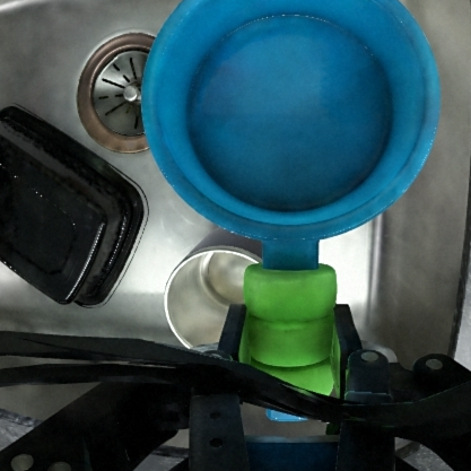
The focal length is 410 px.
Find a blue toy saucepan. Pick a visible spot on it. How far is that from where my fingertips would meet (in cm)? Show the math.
Where the fingertips would meet: pixel (290, 326), depth: about 16.2 cm
Blue toy saucepan: pixel (241, 110), depth: about 18.9 cm
Ahead = object depth - fingertip depth = 18.9 - 16.2 = 2.7 cm
Right of the fingertips: about -2.3 cm
Down from the fingertips: about -9.3 cm
Distance = sqrt(ahead^2 + right^2 + down^2) = sqrt(2.7^2 + (-2.3)^2 + (-9.3)^2) = 10.0 cm
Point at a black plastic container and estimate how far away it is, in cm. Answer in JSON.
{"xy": [18, 172], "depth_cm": 31.9}
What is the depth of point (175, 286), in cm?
30.2
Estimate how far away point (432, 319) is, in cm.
28.1
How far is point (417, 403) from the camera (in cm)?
6.4
